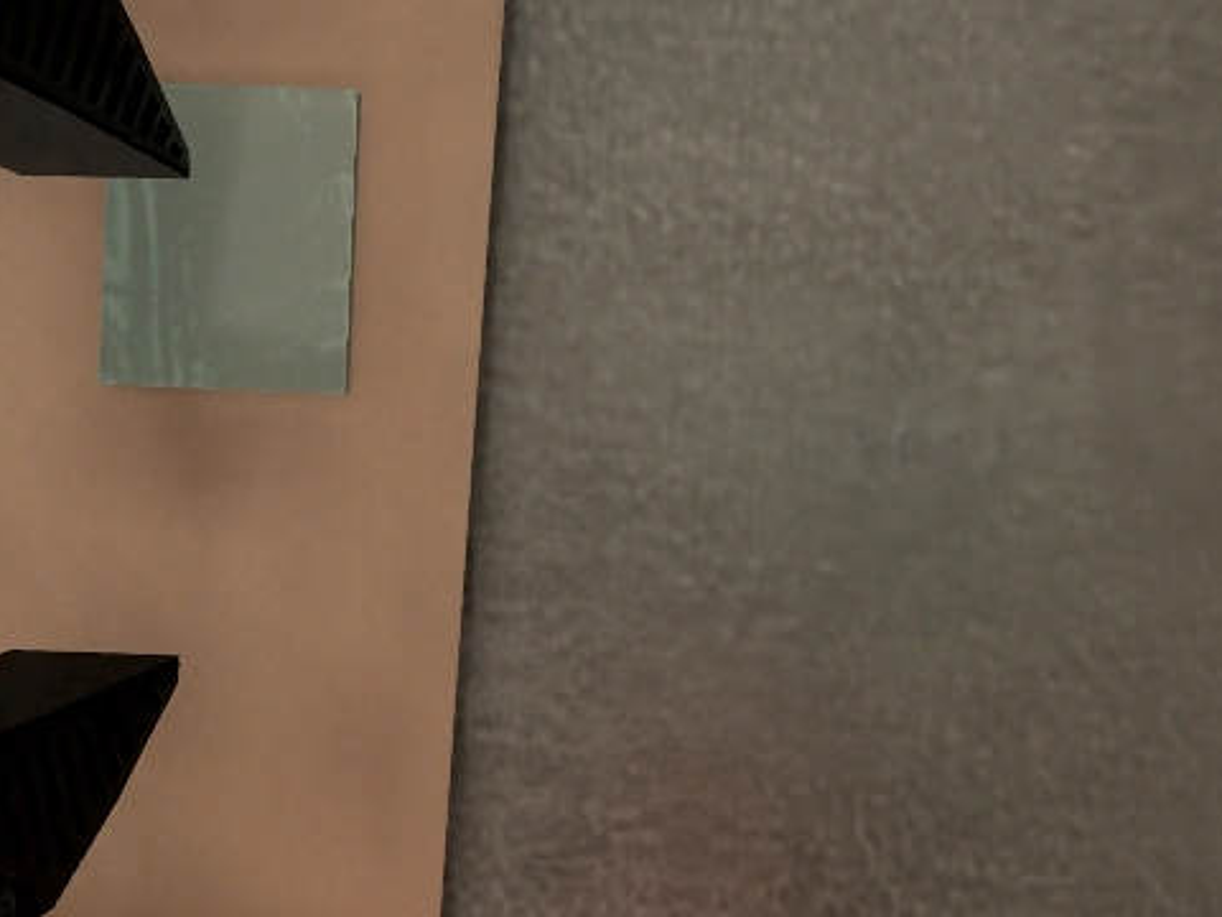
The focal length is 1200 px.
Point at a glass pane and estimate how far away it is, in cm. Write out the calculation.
Position in the image: (204, 253)
Opposite edges: (223, 389), (236, 86)
Apparent size = √((236 − 223)² + (389 − 86)²) = 303 px
Physical size ≈ 5.3 cm
Depth = focal length × physical size ÷ apparent size = 1200 × 5.3 ÷ 303 = 21.0 cm
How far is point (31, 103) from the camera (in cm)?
14.9
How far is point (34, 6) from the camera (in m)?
0.144
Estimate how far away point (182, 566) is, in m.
0.216
